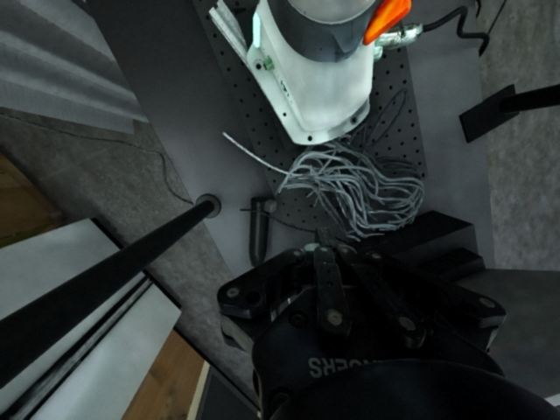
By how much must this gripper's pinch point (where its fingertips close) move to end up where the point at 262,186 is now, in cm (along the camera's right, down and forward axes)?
(-7.4, -7.3, 22.7)

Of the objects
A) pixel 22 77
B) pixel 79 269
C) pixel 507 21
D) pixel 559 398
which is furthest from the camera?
pixel 507 21

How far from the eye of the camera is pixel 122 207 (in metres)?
1.25

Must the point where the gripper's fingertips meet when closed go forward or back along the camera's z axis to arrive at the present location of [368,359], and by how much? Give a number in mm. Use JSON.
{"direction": "back", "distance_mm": 108}

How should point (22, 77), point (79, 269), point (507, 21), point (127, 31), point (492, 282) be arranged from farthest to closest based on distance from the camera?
point (507, 21) > point (79, 269) > point (22, 77) > point (127, 31) > point (492, 282)

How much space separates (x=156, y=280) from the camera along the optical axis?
1400 mm

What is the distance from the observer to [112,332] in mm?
960

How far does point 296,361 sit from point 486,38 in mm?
559

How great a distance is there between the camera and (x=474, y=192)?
42.2 cm

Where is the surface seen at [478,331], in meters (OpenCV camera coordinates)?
(0.081, 0.049, 0.079)

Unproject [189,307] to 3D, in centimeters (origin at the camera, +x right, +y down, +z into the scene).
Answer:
(-70.1, 75.5, 149.6)

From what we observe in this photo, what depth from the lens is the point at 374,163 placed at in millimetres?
355

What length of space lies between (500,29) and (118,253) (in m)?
1.97

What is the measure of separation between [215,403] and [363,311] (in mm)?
1919

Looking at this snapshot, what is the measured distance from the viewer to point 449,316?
0.09m

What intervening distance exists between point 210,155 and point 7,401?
1053mm

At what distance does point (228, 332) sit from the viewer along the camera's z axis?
0.09 metres

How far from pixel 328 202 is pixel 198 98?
305mm

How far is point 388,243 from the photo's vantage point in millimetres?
386

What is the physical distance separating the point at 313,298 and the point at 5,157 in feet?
6.34

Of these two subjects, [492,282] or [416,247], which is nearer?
[492,282]

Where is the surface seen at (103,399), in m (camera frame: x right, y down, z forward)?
(-0.737, 0.792, 0.809)

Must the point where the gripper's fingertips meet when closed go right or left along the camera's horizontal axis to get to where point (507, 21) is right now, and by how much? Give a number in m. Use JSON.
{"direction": "right", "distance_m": 1.234}

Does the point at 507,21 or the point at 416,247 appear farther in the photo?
the point at 507,21

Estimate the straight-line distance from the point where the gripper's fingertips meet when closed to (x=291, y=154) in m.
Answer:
0.24

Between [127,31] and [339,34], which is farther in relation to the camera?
[127,31]

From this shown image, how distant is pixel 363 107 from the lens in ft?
1.04
